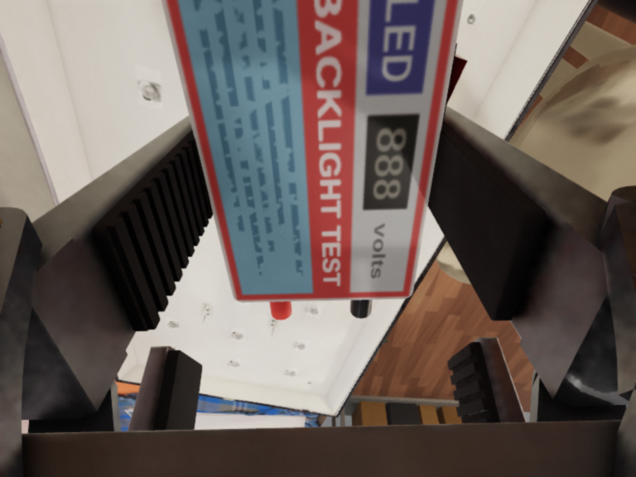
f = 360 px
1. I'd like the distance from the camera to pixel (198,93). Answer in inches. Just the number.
3.0
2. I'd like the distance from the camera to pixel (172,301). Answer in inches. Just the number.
25.6
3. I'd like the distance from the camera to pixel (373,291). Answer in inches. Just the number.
4.4
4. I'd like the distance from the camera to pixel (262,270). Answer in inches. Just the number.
4.2
